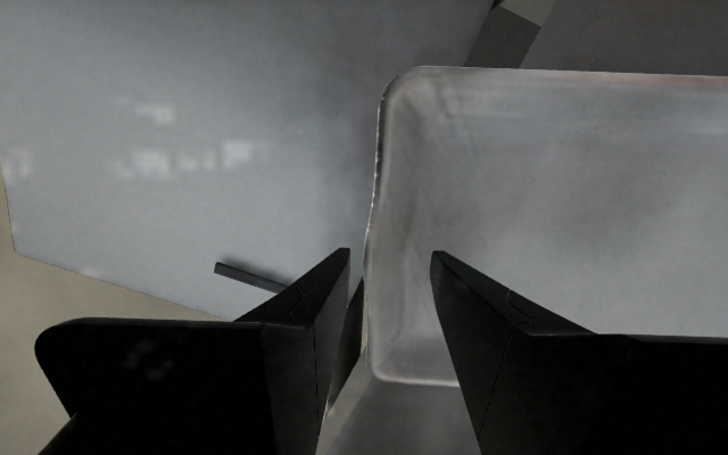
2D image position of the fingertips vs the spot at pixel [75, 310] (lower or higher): higher
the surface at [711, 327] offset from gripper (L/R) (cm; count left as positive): -15
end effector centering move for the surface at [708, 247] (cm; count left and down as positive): -13, 0
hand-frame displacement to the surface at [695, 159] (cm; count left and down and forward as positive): -11, -4, 1
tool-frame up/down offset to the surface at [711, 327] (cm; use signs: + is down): 4
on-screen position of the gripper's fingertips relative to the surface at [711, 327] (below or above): above
